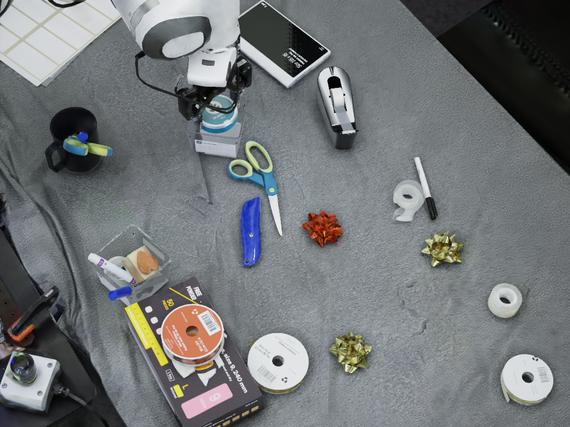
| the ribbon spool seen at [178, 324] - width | 0.10 m |
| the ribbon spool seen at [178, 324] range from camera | 1.62 m |
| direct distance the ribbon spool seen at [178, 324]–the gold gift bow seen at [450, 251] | 0.50 m |
